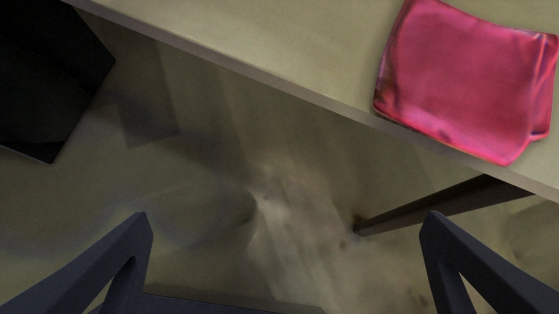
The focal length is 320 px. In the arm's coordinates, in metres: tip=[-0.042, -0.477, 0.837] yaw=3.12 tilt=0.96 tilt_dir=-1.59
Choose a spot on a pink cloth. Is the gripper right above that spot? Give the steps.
Pink cloth: pixel (494, 100)
Spot straight below the gripper: (279, 252)
Gap right in the image ≈ 0.200 m
Gap up in the image ≈ 0.128 m
Image right, in the arm's axes = (cos(yaw), sin(yaw)) = (cos(3.12), sin(3.12)) = (-1.000, 0.022)
Image up, in the arm's axes = (-sin(yaw), cos(yaw)) = (-0.022, -1.000)
Move = gap right × image right + gap up × image up = 0.200 × (-1.000, 0.022) + 0.128 × (-0.022, -1.000) = (-0.203, -0.124) m
New position = tip + move = (-0.042, -0.477) + (-0.203, -0.124) = (-0.245, -0.601) m
Distance to move = √((-0.203)² + (-0.124)²) = 0.238 m
Lined up (within 0.02 m)? 0.238 ≥ 0.02, so no
